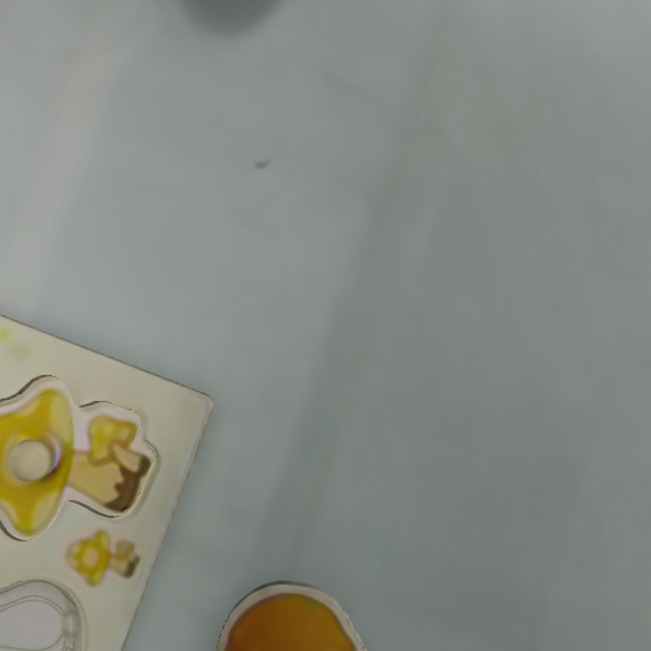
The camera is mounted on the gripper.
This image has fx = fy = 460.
Find the depth of the spot at (305,643).

5.5 inches

Quick check: how far is the spot at (102,410) from the spot at (14,511)?

1.7 inches

Quick one: depth of the spot at (102,410)?

5.7 inches

Range to the spot at (12,570)?

5.4 inches

Checking: how far is the spot at (309,634) from my camera right now?

5.5 inches

What distance is the spot at (29,546) from the camera at?

5.5 inches

How far away from the viewer does the spot at (14,511) sit?

5.5 inches

Check: the spot at (102,406) nearer than 4 inches to camera? Reply YES or NO.

NO

